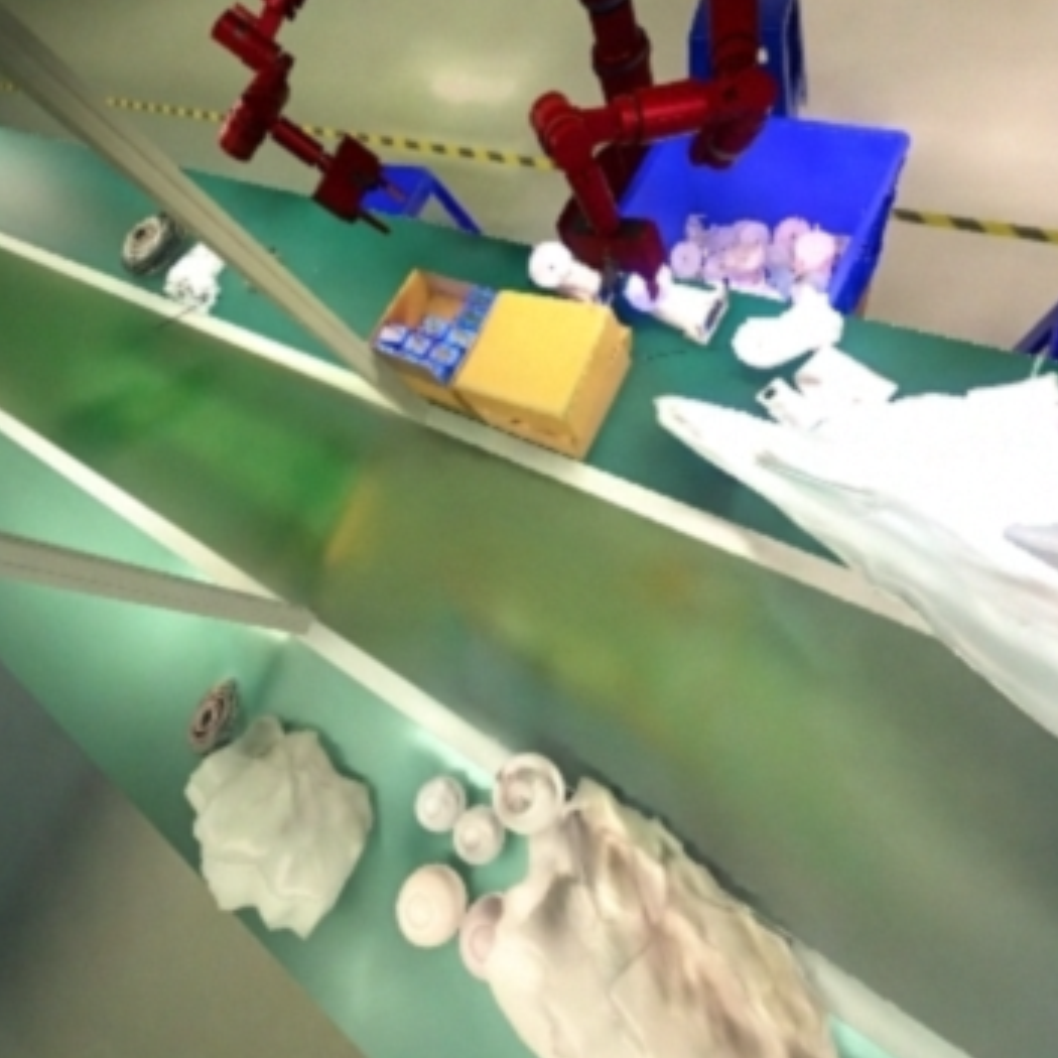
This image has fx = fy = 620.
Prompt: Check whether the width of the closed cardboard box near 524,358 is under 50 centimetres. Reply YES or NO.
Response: YES

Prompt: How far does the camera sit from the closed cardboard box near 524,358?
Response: 99.9 centimetres

